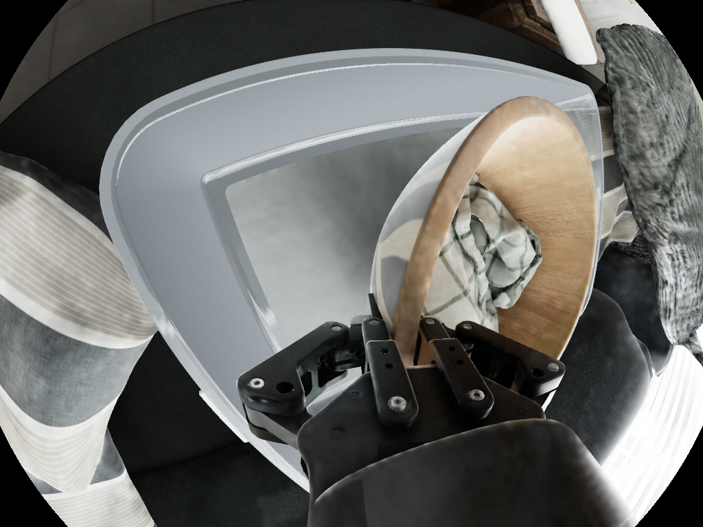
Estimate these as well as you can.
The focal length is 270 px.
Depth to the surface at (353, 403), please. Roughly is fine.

3 inches

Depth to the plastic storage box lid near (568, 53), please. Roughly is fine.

17 inches

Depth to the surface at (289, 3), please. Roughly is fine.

8 inches

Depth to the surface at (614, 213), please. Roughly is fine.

14 inches

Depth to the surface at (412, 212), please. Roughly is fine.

5 inches

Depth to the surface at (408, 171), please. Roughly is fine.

12 inches

